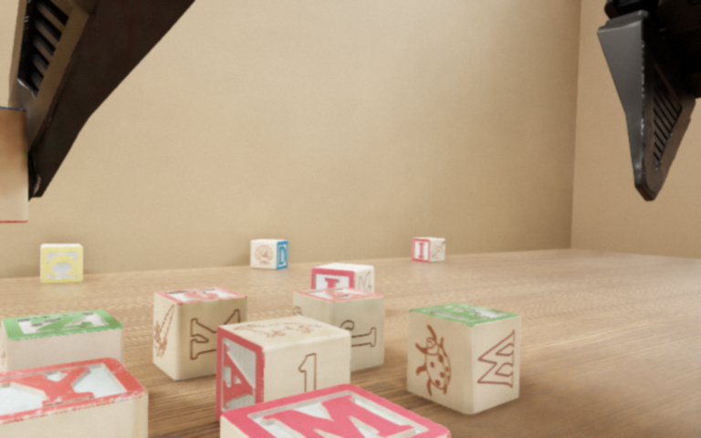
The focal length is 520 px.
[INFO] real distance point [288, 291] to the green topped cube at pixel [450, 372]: 9.8 inches
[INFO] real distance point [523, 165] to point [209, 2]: 22.3 inches
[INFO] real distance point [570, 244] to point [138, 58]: 37.9 inches
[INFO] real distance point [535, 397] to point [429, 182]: 22.5 inches
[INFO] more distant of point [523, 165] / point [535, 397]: Point [523, 165]
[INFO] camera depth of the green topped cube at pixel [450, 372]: 7.0 inches
